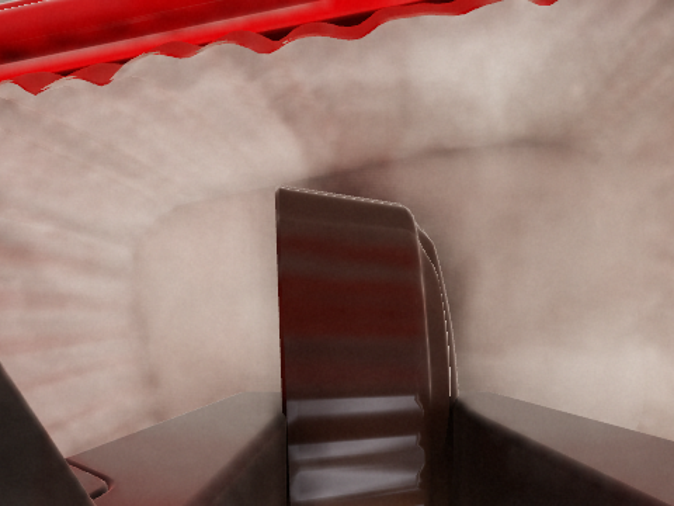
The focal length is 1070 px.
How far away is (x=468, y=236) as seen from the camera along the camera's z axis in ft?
0.357

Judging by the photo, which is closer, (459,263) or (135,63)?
(135,63)

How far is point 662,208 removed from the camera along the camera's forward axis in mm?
106

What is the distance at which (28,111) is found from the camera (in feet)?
0.306

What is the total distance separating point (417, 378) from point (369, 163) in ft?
0.102

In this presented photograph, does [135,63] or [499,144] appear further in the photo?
[499,144]

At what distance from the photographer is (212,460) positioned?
6.2cm

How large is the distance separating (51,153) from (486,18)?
4.2 cm

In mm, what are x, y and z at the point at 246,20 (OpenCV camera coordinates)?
(-8, -19, 89)

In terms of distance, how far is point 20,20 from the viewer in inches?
1.76

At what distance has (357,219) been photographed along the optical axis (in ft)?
0.291

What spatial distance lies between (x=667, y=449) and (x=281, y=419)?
0.090 feet

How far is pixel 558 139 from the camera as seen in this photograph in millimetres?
106

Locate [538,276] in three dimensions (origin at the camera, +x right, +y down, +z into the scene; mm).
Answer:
(20, 2, 109)

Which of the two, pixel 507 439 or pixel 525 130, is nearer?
pixel 507 439

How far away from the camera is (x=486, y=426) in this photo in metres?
0.077

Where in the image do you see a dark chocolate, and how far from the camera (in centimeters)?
(347, 444), 8.2 centimeters

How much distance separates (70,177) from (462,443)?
46mm
